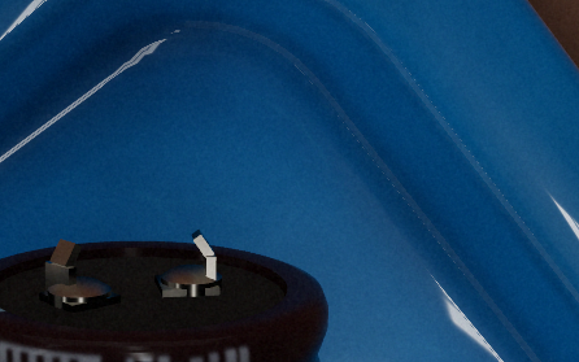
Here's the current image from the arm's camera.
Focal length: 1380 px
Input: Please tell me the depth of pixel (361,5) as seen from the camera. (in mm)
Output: 163 mm
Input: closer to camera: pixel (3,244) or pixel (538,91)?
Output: Pixel (538,91)
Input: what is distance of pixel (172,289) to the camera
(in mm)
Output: 113 mm
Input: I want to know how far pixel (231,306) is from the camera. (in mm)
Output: 111 mm
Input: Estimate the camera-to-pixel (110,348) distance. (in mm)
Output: 99 mm
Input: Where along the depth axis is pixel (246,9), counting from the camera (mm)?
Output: 186 mm
